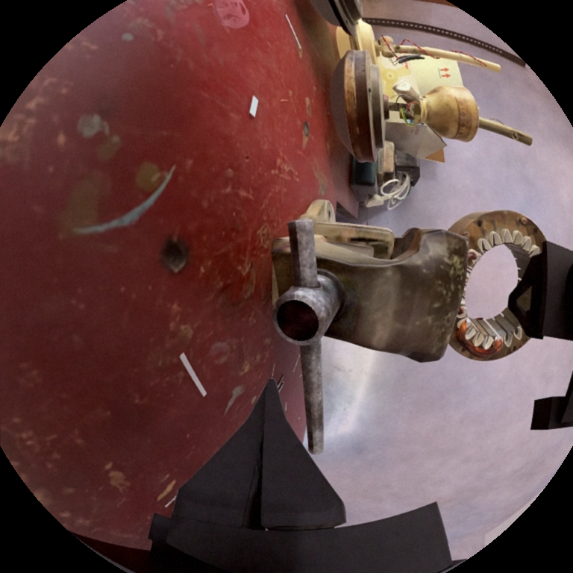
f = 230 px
<question>sideways move needed to align with the fan motor located at column 365, row 104?</question>
<answer>right 114 mm</answer>
<question>Could you tell me the side and height adjustment to line the gripper up with the bench vise located at column 332, row 264?</question>
<answer>right 34 mm / up 51 mm</answer>
<question>How much space is there between your fingertips and the spot at pixel column 301, row 335?</question>
<answer>34 mm</answer>
<question>340 mm forward along the gripper axis — would that still leave it short of the fan motor located at column 365, row 104?</question>
<answer>no</answer>
<question>Gripper needs to face the spot at pixel column 287, row 239. What's the shift across and up/down?</question>
<answer>right 9 mm / up 51 mm</answer>
<question>vertical offset, wrist-cam image, gripper line to the fan motor located at column 365, row 104</question>
<answer>up 220 mm</answer>
<question>How much space is there between your fingertips and the spot at pixel column 359, row 121?</question>
<answer>331 mm</answer>
